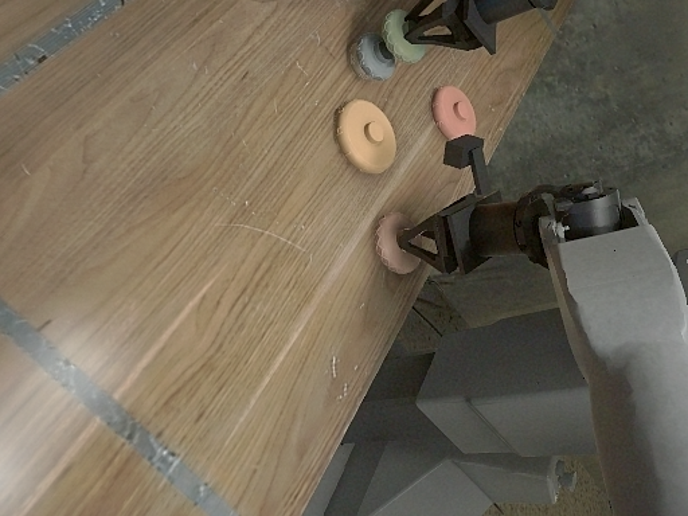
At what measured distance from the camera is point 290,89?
0.79 meters

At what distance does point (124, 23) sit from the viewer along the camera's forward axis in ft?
2.17

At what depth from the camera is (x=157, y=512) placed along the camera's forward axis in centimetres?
57.5

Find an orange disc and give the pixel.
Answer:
[368, 155]

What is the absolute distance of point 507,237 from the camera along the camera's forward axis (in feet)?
2.31

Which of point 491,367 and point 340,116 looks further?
point 491,367

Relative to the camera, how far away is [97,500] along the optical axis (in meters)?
0.55

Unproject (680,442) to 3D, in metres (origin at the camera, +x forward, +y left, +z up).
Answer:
(0.479, -0.233, -0.128)

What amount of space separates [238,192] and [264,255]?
2.74 inches

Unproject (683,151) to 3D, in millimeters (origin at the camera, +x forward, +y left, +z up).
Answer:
(1571, -770, 243)

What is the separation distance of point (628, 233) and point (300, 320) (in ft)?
1.08

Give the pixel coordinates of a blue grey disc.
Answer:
[372,66]

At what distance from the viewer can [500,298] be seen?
84.94 inches

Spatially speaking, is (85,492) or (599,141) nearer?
(85,492)

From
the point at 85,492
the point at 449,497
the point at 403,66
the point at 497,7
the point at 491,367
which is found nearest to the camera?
the point at 85,492

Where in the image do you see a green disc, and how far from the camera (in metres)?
[414, 51], 0.830 metres

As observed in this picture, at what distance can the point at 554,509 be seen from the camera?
2.39 m

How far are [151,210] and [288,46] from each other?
0.937 ft

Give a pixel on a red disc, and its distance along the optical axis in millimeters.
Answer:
(449, 108), 961 millimeters

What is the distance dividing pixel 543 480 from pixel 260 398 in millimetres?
814

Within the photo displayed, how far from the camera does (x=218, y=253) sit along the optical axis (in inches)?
26.53
